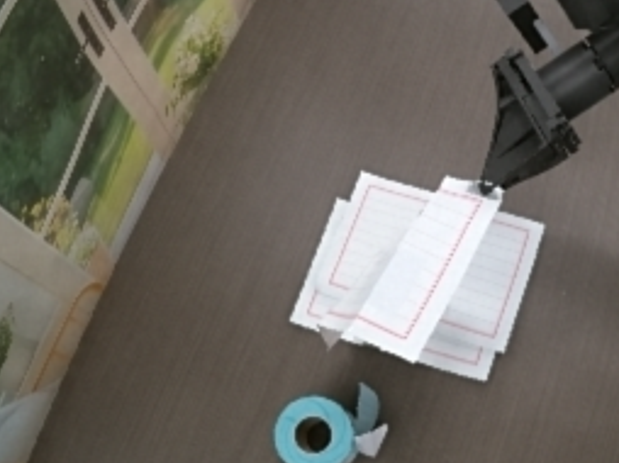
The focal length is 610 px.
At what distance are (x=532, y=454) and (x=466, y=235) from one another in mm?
298

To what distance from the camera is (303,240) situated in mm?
808

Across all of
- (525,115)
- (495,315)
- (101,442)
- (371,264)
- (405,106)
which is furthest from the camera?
(405,106)

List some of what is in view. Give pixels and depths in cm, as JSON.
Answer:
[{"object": "light blue label roll", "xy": [344, 422], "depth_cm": 64.6}, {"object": "white document sheet", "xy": [447, 225], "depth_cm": 54.7}]

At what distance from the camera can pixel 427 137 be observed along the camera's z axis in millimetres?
825

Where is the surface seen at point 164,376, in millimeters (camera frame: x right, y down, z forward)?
(-189, 193, 776)

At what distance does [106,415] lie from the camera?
2.529ft

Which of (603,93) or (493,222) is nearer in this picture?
(603,93)

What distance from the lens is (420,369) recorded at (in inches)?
27.96

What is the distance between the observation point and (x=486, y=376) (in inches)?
26.80

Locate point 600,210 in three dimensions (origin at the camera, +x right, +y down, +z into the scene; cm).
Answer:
(37.5, -1.9, 72.9)

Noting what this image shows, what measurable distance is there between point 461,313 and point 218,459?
347 millimetres

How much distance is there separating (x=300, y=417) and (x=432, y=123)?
1.433 feet

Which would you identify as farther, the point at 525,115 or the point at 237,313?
the point at 237,313

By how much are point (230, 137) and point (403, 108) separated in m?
0.259

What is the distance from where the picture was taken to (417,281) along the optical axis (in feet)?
1.738

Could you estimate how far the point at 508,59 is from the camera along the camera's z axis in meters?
0.510

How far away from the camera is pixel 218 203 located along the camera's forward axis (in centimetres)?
85.8
